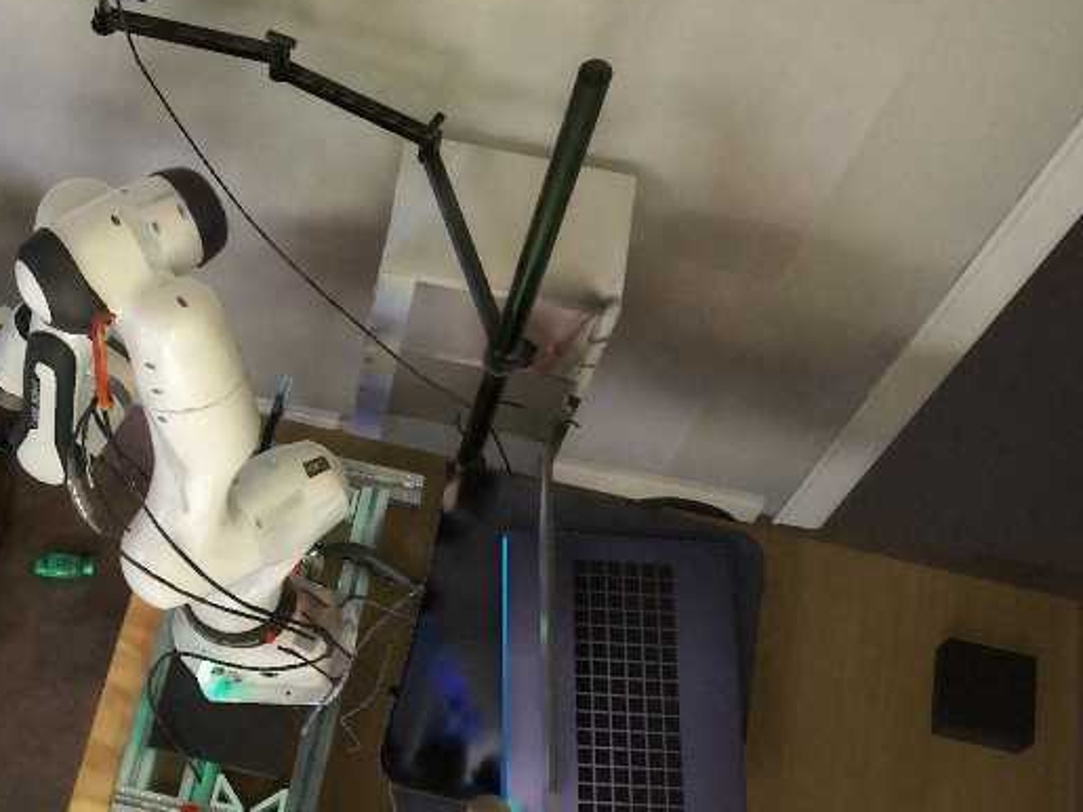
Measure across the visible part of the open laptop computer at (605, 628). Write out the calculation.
True size ~ 27.0 cm
Endpoints: (502, 628), (736, 628)
Apparent size = 736 - 502 = 234 px
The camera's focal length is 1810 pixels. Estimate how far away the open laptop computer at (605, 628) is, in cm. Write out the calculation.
Depth = focal length * true size / apparent size = 1810 * 27.0 / 234 = 208.8 cm
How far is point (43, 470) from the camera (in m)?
2.08
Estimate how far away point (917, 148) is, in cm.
229.5
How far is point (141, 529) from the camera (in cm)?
185.6
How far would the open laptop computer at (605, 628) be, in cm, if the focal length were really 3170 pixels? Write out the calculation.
Depth = focal length * true size / apparent size = 3170 * 27.0 / 234 = 365.8 cm
